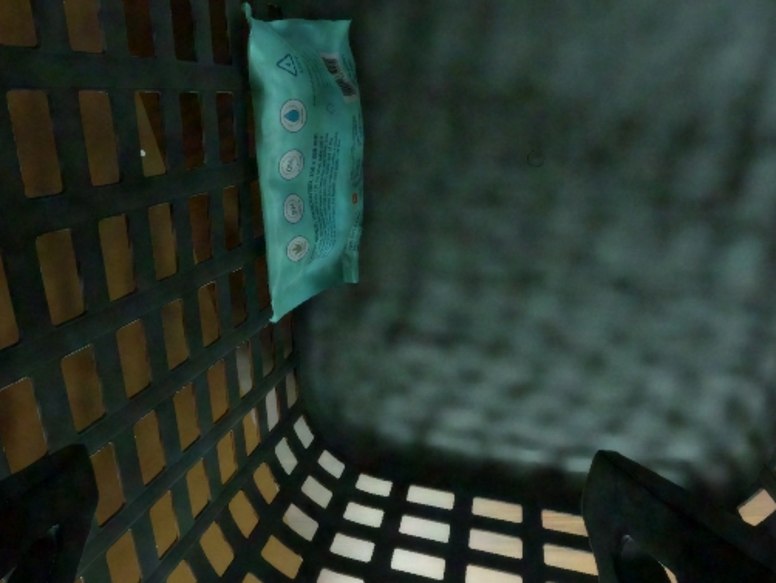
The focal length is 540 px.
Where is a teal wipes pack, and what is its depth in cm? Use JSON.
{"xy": [289, 67], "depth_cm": 21.0}
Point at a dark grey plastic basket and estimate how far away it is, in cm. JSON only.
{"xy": [595, 260], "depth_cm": 25.6}
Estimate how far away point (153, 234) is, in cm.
32.9
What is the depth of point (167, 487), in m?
0.210
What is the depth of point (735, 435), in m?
0.263
